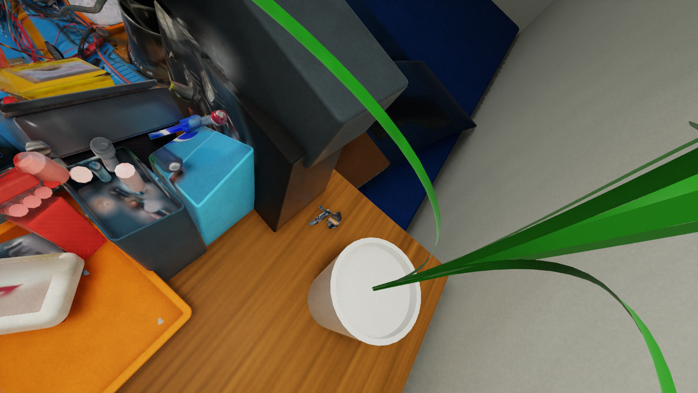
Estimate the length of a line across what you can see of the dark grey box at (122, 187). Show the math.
Real size ~ 5.5 cm
Edge pixels: (95, 224), (142, 162)
Size in the image = sqrt((142 - 95)**2 + (224 - 162)**2) = 78 px
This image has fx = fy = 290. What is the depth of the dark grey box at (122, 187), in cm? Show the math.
Depth = focal length * real size / size in the image = 290 * 5.5 / 78 = 20.4 cm
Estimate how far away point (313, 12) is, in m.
0.208
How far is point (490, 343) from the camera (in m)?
0.321
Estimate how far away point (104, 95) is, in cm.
21.4
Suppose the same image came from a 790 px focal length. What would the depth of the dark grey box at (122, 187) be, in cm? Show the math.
Depth = focal length * real size / size in the image = 790 * 5.5 / 78 = 55.7 cm
